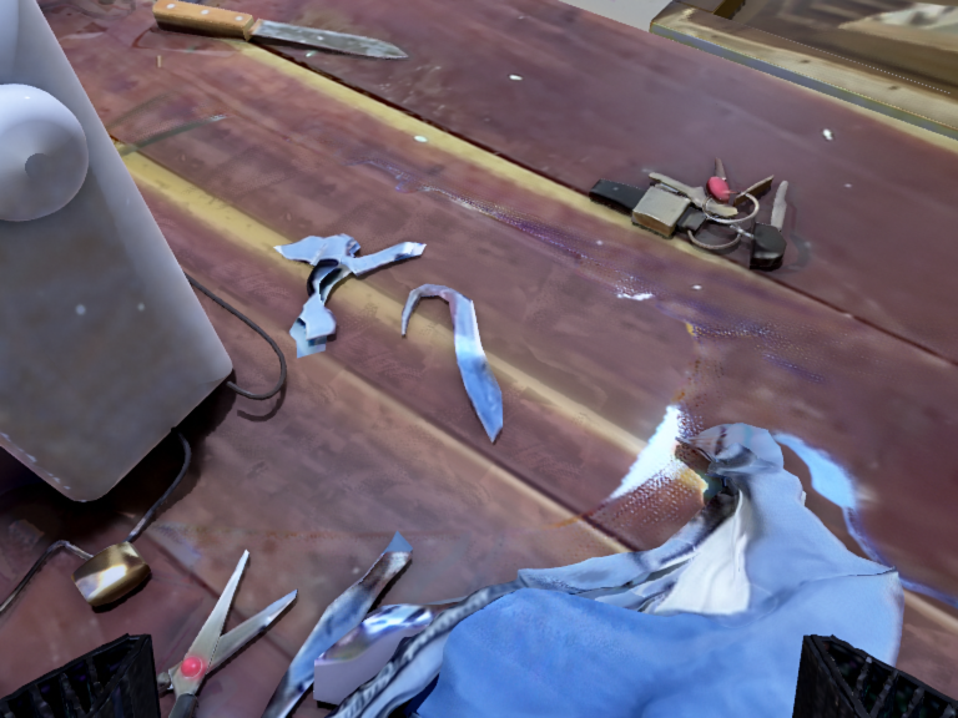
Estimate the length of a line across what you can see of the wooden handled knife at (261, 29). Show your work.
Actual size: about 23.3 cm
Edge pixels: (152, 12), (402, 51)
Size in pixels = sqrt((402 - 152)^2 + (51 - 12)^2) = 253 px
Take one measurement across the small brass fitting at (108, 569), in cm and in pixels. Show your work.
Actual size: about 2.5 cm
Edge pixels: (97, 553), (125, 594)
Size in pixels = sqrt((125 - 97)^2 + (594 - 553)^2) = 50 px
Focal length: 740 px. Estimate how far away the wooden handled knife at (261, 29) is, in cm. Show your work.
Distance = focal length * actual size / size in pixels = 740 * 23.3 / 253 = 68.2 cm
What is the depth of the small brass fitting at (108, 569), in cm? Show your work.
Distance = focal length * actual size / size in pixels = 740 * 2.5 / 50 = 37.0 cm
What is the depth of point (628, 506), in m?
0.41
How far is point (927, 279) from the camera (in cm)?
49.5
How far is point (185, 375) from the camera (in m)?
0.40
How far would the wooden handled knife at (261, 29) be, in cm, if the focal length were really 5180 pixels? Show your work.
Distance = focal length * actual size / size in pixels = 5180 * 23.3 / 253 = 477.1 cm
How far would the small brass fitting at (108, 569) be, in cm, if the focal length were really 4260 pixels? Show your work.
Distance = focal length * actual size / size in pixels = 4260 * 2.5 / 50 = 213.0 cm
